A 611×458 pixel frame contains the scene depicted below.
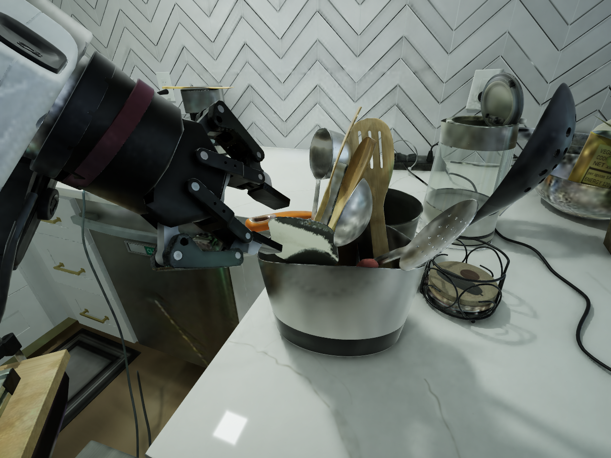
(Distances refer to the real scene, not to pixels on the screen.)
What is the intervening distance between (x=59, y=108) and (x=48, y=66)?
51 mm

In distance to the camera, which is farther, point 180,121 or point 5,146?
point 180,121

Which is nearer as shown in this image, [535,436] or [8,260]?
[8,260]

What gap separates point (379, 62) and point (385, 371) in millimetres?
1034

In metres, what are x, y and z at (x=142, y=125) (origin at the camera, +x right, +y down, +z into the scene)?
(-0.089, -0.056, 0.164)

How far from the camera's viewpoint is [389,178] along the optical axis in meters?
0.387

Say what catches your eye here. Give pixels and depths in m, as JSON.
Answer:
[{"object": "steel skimmer", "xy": [413, 260], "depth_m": 0.273}, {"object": "round black wire holder", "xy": [493, 310], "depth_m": 0.444}, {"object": "black slotted spoon", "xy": [542, 161], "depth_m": 0.225}]

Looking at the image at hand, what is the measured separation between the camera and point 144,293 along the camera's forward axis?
1.173 meters

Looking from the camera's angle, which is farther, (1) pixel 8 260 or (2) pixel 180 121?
(2) pixel 180 121

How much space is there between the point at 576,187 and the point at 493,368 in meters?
0.516

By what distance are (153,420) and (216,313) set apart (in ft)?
1.937

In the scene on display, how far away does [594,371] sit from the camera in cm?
37.7

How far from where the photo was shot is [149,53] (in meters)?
1.356

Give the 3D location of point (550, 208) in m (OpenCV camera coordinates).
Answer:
(0.627, -0.052, 0.769)

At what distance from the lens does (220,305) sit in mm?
1035

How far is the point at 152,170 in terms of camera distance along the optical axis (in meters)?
0.171

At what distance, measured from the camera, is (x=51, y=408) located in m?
0.597

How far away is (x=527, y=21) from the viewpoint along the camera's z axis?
0.878 metres
